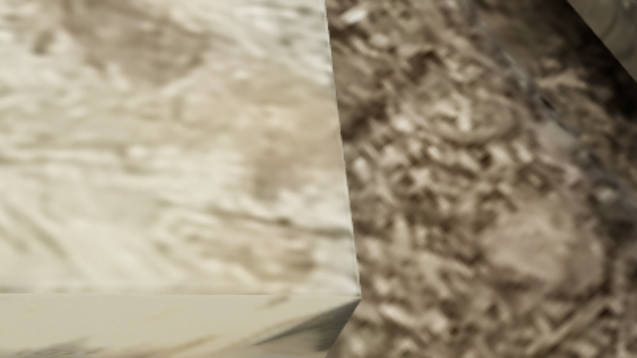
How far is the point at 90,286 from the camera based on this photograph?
236 millimetres

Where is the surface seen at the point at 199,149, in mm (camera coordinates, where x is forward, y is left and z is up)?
(255, 22, 6)

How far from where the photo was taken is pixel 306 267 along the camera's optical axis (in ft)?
0.813

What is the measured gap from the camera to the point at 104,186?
0.246 m

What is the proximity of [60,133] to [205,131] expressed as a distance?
27 mm

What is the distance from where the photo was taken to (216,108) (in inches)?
10.23

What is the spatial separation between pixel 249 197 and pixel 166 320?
2.7cm

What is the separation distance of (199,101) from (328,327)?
49 millimetres

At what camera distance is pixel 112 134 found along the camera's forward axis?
25.2 centimetres

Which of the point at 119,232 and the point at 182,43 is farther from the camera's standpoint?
the point at 182,43

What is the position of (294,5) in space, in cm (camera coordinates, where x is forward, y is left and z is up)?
(27.6, 0.5, 3.5)

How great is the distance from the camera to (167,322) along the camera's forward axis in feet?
0.821

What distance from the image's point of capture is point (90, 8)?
0.867ft

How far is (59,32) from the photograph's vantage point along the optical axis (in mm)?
260

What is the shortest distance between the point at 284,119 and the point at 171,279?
0.041 m
